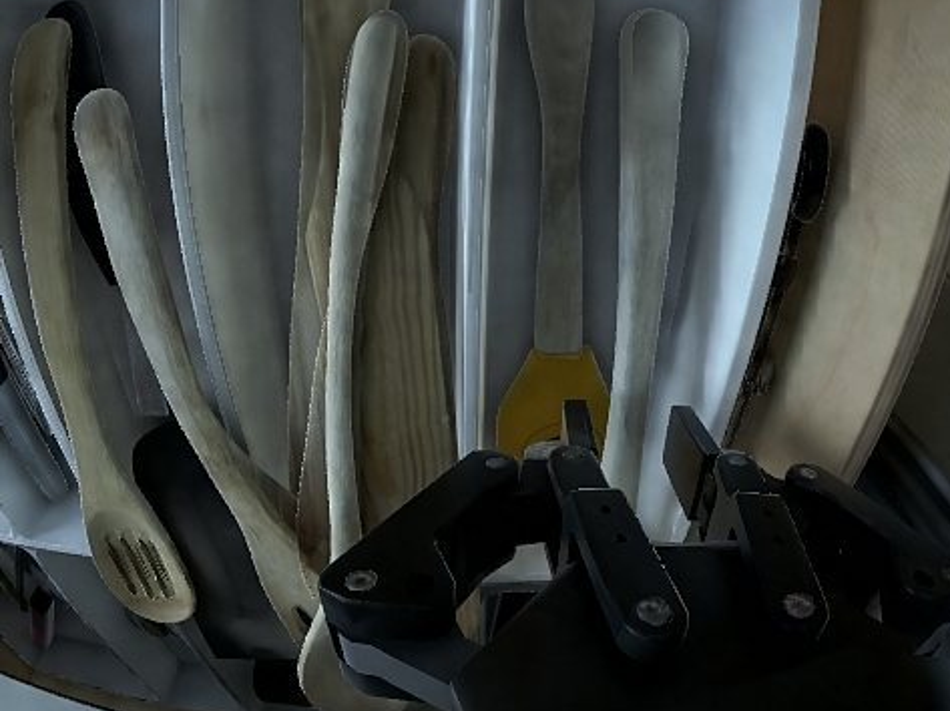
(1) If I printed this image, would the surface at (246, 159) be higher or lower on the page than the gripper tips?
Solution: higher
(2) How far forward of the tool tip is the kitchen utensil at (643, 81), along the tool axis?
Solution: 2 cm
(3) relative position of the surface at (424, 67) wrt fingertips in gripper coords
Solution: left by 7 cm, then up by 12 cm, then forward by 1 cm
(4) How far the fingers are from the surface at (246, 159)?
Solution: 17 cm
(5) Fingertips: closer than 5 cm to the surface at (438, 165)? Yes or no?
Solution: no
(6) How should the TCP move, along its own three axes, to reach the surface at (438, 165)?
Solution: left by 6 cm, then up by 8 cm, then forward by 1 cm
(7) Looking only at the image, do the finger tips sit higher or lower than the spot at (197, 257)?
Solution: lower
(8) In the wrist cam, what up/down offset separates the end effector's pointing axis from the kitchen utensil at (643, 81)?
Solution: up by 12 cm
